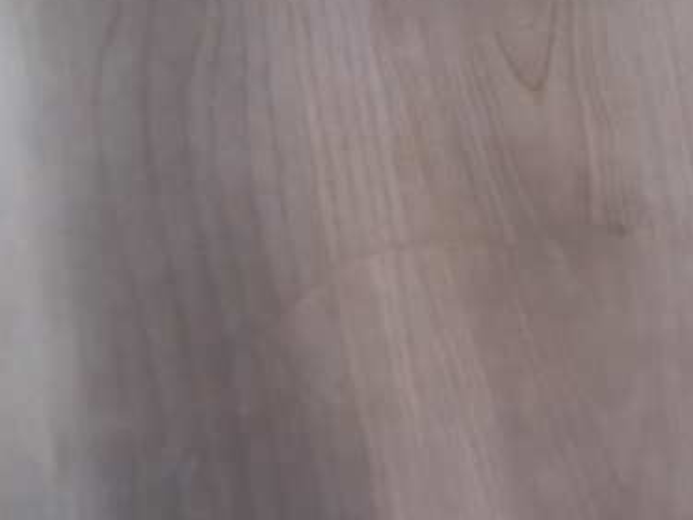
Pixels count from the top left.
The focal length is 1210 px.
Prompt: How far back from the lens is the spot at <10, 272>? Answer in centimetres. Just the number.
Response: 35.1

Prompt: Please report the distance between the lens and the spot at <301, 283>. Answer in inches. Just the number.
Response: 14.0

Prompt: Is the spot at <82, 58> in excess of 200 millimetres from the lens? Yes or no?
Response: yes

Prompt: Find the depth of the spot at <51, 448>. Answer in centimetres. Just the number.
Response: 34.4

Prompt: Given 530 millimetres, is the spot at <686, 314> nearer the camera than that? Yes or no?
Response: yes

